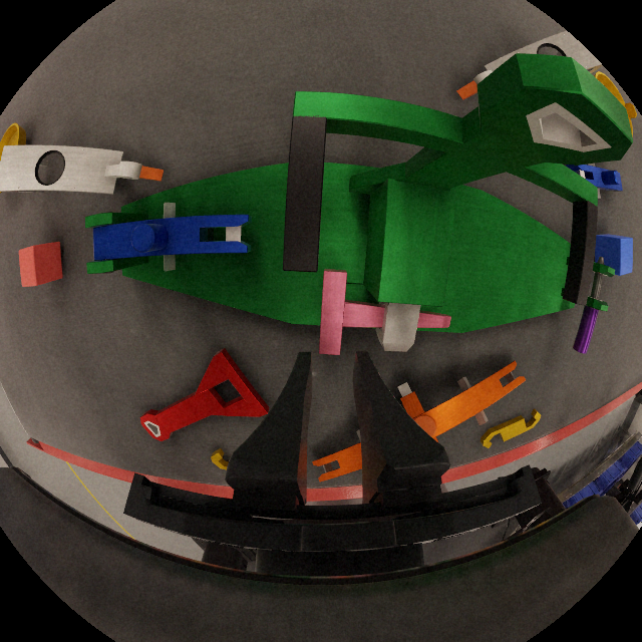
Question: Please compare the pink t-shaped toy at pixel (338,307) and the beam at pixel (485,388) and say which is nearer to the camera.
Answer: pink t-shaped toy

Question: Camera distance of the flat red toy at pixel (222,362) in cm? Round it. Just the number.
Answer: 18

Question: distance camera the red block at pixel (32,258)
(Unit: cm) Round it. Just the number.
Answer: 12

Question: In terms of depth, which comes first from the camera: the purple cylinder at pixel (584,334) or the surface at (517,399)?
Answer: purple cylinder at pixel (584,334)

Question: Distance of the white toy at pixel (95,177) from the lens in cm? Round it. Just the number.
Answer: 12

